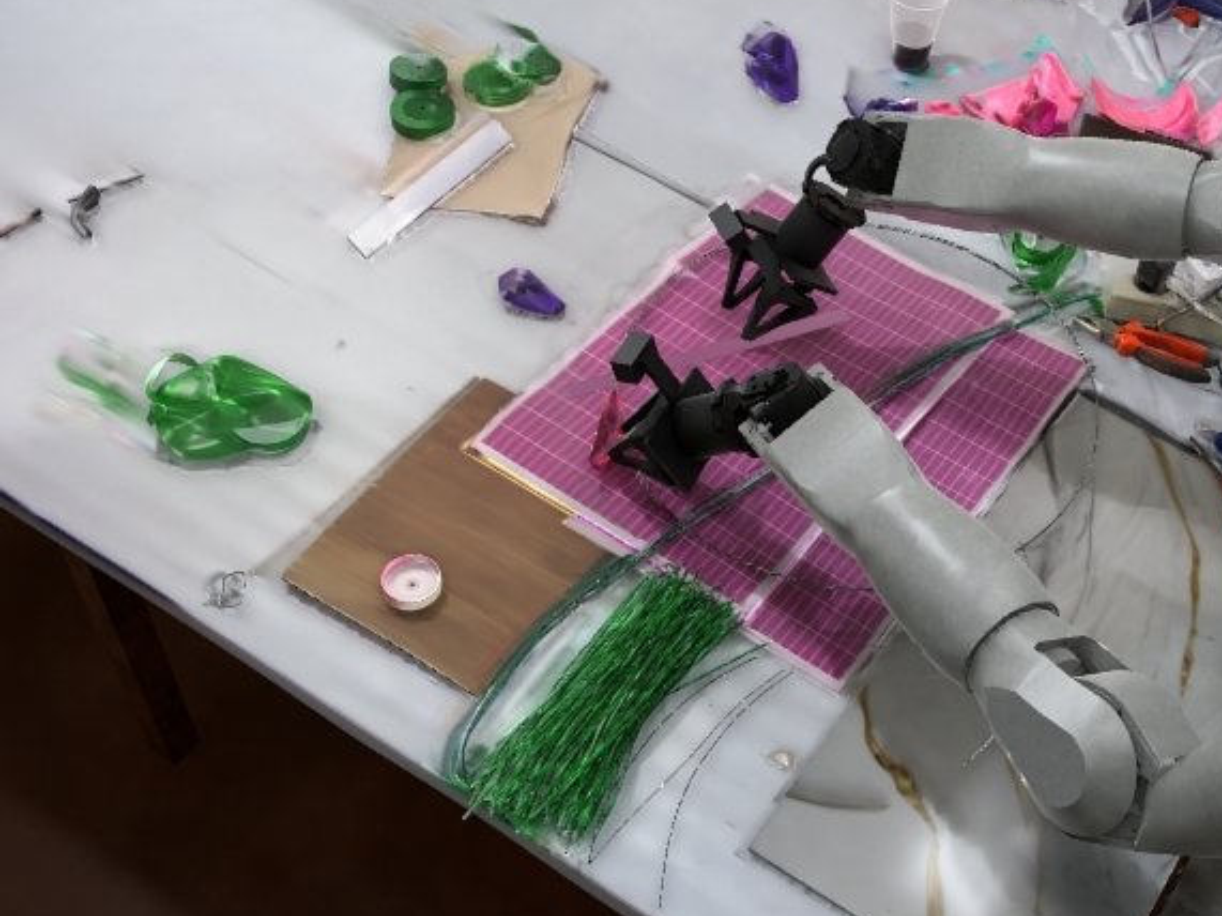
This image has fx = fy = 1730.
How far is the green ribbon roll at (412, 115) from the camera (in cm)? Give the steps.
Real size: about 7.3 cm
Edge pixels: (389, 115), (455, 115)
Size in the image = 455 - 389 = 66 px
Depth = focal length * real size / size in the image = 1730 * 7.3 / 66 = 191.3 cm
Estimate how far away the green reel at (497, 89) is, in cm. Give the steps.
Real size: about 7.9 cm
Edge pixels: (464, 66), (517, 104)
Size in the image = sqrt((517 - 464)^2 + (104 - 66)^2) = 65 px
Depth = focal length * real size / size in the image = 1730 * 7.9 / 65 = 210.3 cm
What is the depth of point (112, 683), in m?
2.273
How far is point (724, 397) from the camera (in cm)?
151.3
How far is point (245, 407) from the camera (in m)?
1.660
